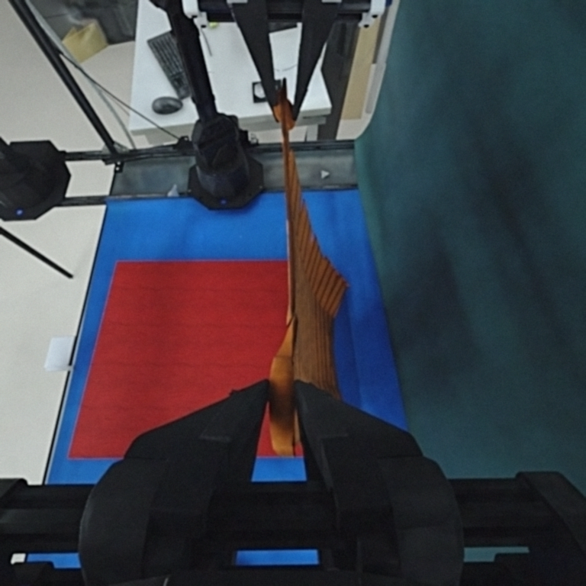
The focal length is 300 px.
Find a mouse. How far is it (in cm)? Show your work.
Pixel: (175, 104)
Edges: (152, 105), (182, 105)
Size in the image = 182 − 152 = 30 px
Actual size ≈ 9.5 cm
Distance = focal length × actual size ÷ size in the image = 300 × 9.5 ÷ 30 = 95.0 cm
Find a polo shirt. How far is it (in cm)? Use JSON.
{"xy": [313, 355], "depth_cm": 46.0}
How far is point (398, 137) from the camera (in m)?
0.645
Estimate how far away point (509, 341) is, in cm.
35.2
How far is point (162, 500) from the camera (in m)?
0.063
